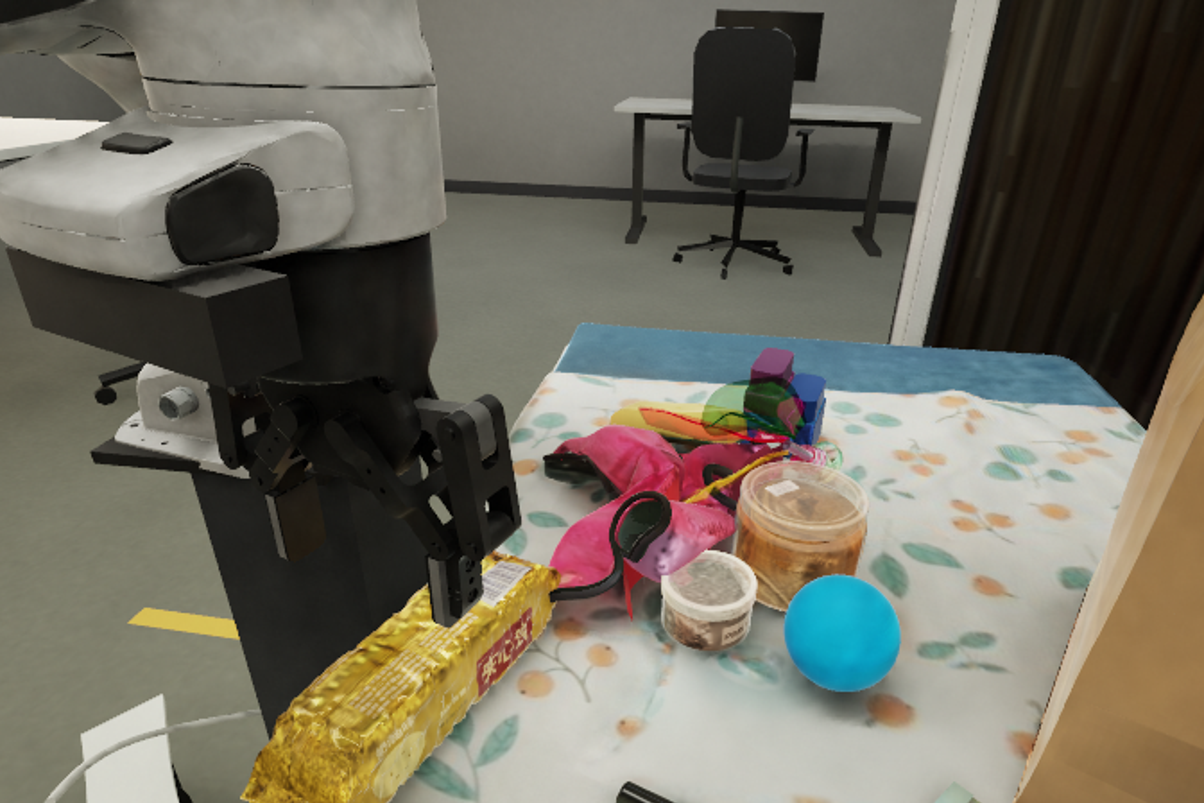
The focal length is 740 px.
the blue ball span across: 6.2 centimeters
the colourful toy at pixel <737, 411>–the blue ball at pixel <837, 613> distance: 17.1 centimeters
nearer of the blue ball and the colourful toy at pixel <737, 411>: the blue ball
the gold snack pack range from camera: 34.9 centimeters
